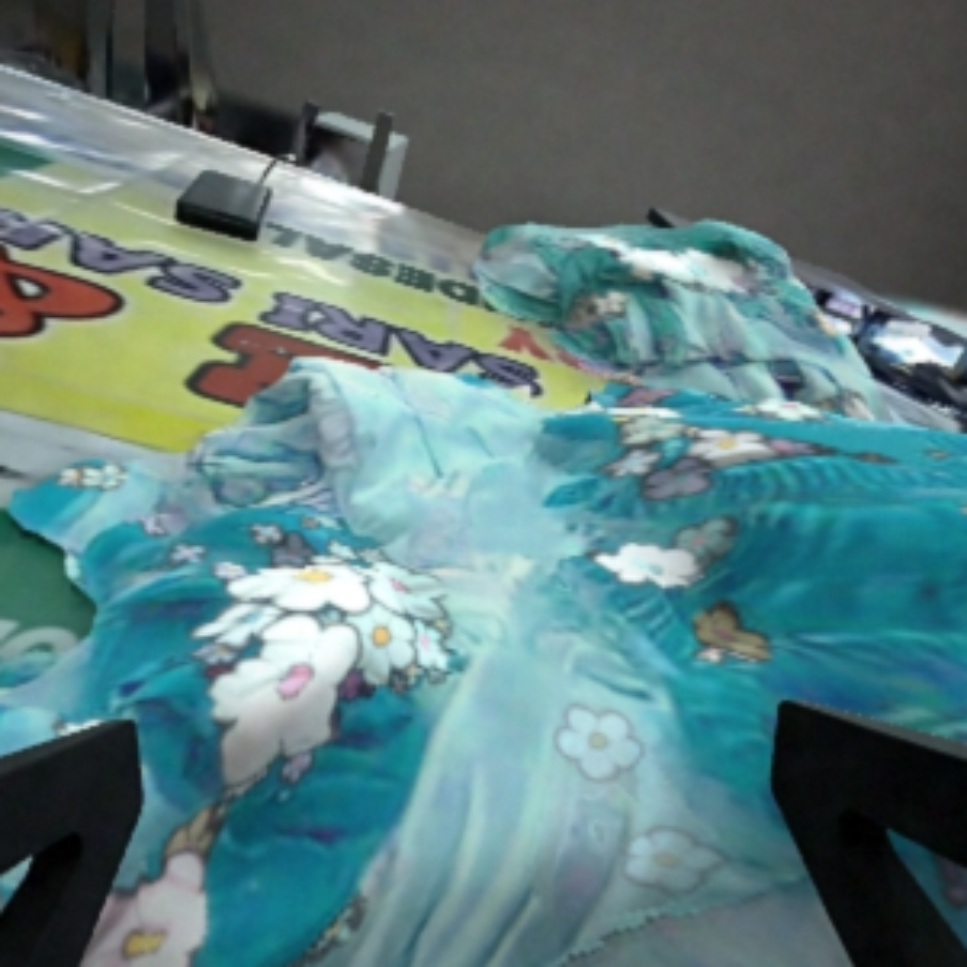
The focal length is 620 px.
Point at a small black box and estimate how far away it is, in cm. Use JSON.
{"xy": [216, 194], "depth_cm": 54.6}
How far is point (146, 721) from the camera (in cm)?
11.8
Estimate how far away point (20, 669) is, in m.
0.168
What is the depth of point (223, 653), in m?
0.114
